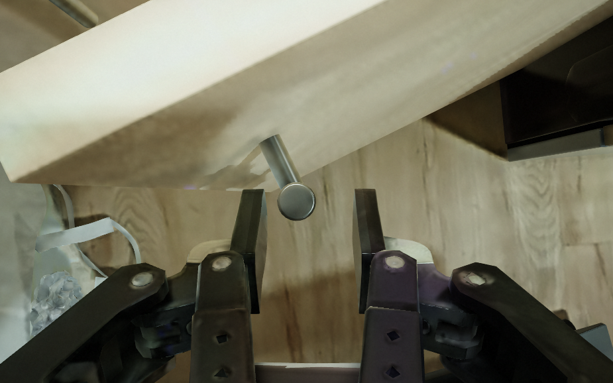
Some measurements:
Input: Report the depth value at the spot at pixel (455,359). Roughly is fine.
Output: approximately 13 cm
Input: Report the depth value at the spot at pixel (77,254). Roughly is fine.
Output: approximately 83 cm
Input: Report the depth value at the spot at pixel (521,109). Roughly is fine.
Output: approximately 75 cm
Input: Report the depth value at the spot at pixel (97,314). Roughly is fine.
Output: approximately 12 cm
